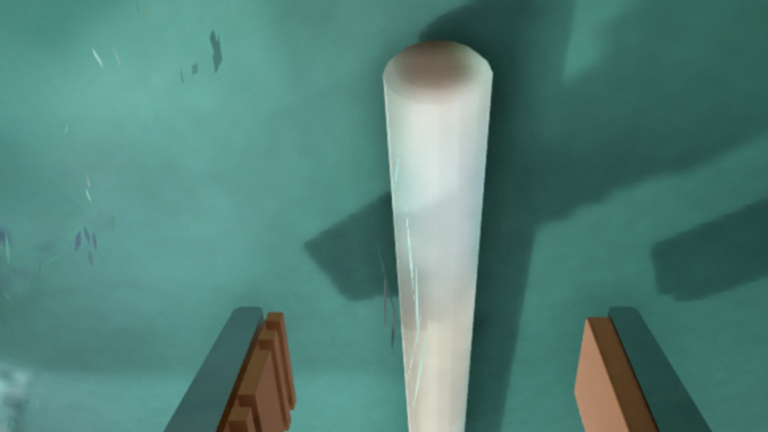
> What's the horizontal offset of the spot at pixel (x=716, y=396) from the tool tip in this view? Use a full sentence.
The left/right displacement of the spot at pixel (x=716, y=396) relative to the tool tip is 0.055 metres to the right.
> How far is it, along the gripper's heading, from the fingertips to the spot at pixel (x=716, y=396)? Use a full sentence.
Measured along the approach axis, the fingertips are short of the spot at pixel (x=716, y=396) by 0.021 metres.
